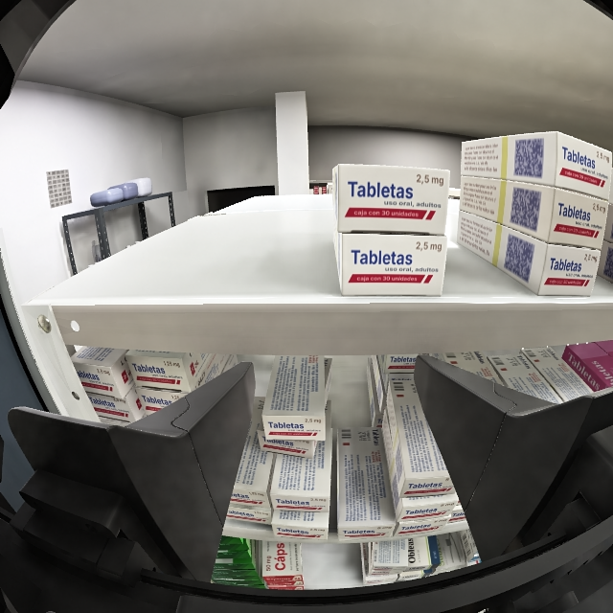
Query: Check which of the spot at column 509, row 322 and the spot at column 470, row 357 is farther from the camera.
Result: The spot at column 470, row 357.
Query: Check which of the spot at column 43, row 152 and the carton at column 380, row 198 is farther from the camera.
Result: The spot at column 43, row 152.
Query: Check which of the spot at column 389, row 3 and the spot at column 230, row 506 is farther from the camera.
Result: The spot at column 389, row 3.
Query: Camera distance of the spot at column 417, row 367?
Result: 10.5 cm.
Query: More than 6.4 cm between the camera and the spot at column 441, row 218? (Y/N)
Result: Y.
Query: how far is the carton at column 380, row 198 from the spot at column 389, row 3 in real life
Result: 134.1 cm.
